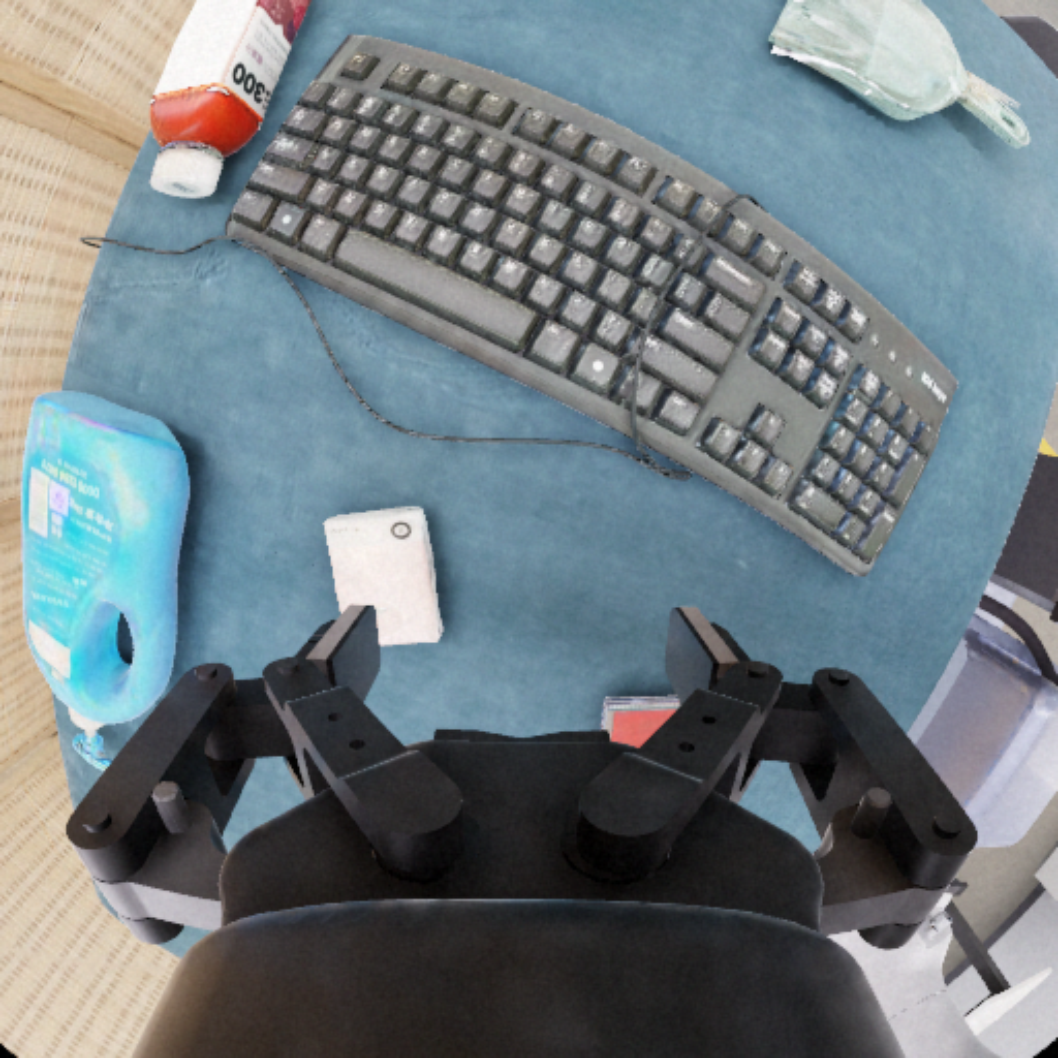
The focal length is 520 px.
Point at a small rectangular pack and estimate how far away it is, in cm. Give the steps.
Pixel: (397, 552)
Opposite edges: (374, 510), (392, 644)
Size in pixels = √((392 − 374)² + (644 − 510)²) = 135 px
Actual size ≈ 7.4 cm
Distance from the camera = focal length × actual size ÷ size in pixels = 520 × 7.4 ÷ 135 = 28.5 cm
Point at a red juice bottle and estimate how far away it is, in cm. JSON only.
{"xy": [203, 96], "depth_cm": 17.0}
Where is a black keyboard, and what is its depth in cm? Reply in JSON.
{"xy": [561, 308], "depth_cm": 24.2}
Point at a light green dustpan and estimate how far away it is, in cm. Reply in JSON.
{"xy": [875, 60], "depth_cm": 18.5}
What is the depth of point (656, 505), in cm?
28.4
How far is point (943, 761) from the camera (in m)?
0.407
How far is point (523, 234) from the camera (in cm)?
22.9
